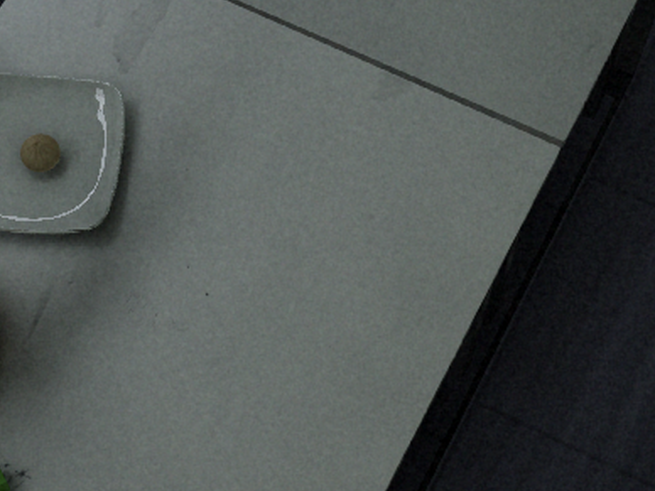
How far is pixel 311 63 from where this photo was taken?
7.536ft

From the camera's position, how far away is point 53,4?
2.329 metres

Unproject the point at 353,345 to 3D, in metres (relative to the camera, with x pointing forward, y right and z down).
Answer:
(2.119, 0.033, 0.127)

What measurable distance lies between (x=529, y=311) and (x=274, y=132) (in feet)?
2.875

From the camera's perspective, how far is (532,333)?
9.659ft

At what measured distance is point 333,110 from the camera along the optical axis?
2.266 metres

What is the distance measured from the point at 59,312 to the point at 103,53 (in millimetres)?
392

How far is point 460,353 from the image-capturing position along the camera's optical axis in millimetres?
2809

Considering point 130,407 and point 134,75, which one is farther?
point 134,75

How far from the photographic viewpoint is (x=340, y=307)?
7.022ft

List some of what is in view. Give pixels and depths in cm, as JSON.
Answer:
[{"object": "white square plate", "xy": [92, 117], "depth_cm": 224.2}]

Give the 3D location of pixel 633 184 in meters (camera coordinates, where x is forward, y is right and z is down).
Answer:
(3.077, 0.567, -0.112)

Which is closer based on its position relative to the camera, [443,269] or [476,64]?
[443,269]

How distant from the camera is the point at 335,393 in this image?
2.090 meters

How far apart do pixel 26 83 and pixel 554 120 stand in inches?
28.37

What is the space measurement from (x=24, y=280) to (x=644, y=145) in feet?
4.588

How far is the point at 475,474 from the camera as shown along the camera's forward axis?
2.829 m

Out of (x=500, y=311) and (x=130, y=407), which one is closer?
(x=130, y=407)
